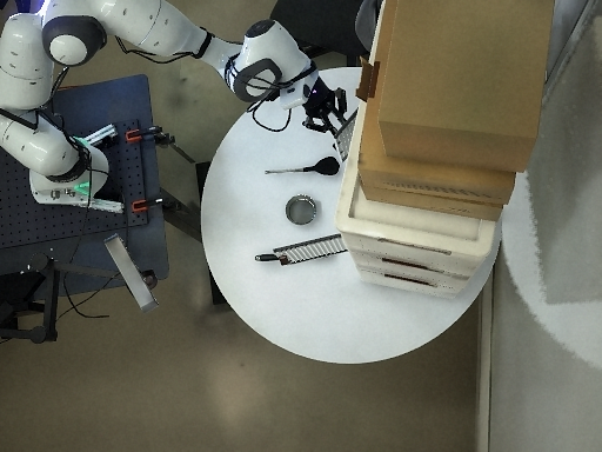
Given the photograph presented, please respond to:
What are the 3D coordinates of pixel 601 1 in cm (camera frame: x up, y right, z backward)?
(33.7, 45.2, -109.7)

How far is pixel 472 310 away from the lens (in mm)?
2809

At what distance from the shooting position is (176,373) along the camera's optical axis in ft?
9.569

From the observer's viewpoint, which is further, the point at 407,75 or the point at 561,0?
the point at 561,0

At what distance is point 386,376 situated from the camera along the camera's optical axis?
9.206ft

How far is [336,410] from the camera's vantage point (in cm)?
280.7

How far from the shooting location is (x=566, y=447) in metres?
1.188

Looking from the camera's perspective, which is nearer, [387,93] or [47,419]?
[387,93]

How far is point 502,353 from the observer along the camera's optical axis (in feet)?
6.534

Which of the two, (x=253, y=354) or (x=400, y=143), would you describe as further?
(x=253, y=354)

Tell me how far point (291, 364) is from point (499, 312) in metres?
1.015

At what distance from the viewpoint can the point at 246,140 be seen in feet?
7.533

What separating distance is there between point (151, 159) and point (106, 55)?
138.5 cm

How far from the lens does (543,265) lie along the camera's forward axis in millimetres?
1456

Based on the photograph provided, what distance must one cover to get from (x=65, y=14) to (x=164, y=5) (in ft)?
0.638

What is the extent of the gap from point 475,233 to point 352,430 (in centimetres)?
164.4

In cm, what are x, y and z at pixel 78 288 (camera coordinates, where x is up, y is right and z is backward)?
(-17.2, -61.0, -199.7)
